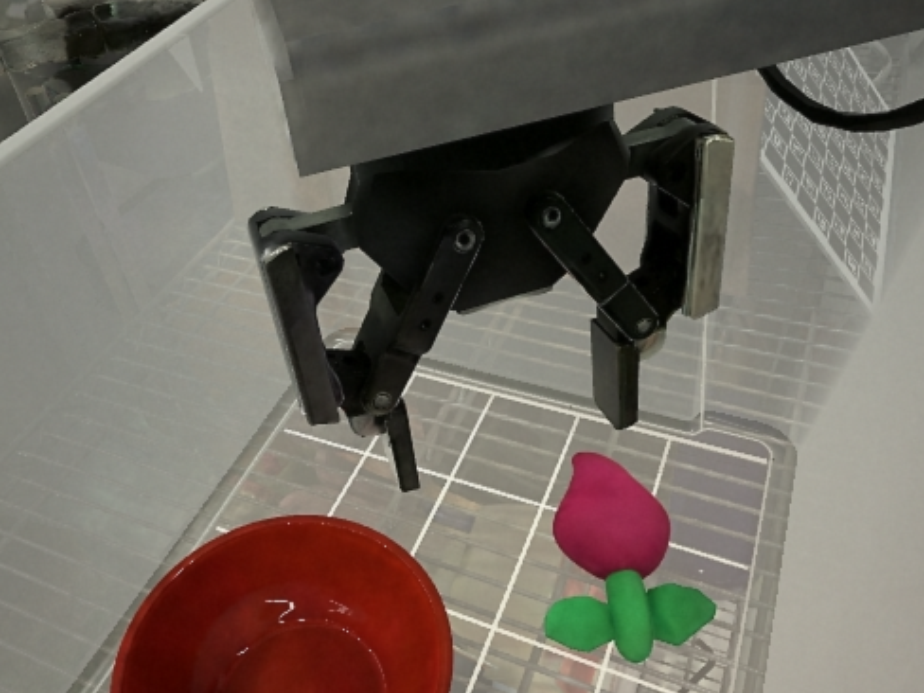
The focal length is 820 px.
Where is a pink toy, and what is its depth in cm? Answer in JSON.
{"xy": [620, 529], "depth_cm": 42.4}
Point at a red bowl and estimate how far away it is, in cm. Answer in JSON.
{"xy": [269, 680], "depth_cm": 42.5}
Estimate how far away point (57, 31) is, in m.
0.88
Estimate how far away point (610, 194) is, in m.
0.24
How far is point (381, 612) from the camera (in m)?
0.43
